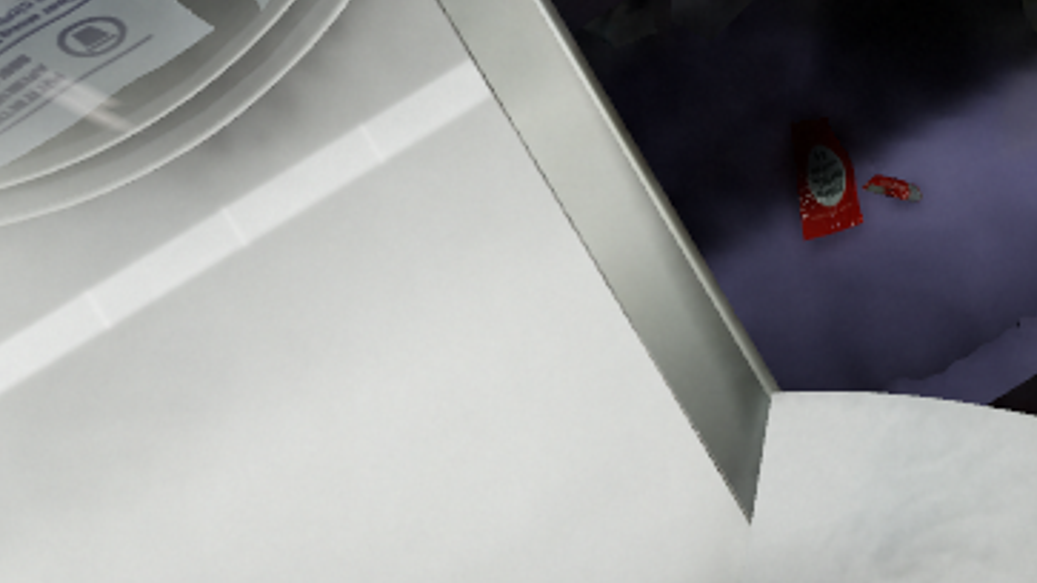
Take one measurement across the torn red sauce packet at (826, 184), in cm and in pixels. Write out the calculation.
True span ≈ 6.9 cm
Endpoints: (817, 120), (833, 233)
Apparent span = √((833 − 817)² + (233 − 120)²) = 114 px
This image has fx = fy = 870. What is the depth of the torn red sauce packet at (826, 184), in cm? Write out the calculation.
Distance = focal length × true span / apparent span = 870 × 6.9 / 114 = 52.7 cm
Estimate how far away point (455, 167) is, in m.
0.167
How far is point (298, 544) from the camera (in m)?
0.171
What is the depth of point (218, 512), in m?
0.170
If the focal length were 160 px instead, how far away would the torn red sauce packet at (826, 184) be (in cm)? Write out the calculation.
Distance = focal length × true span / apparent span = 160 × 6.9 / 114 = 9.7 cm
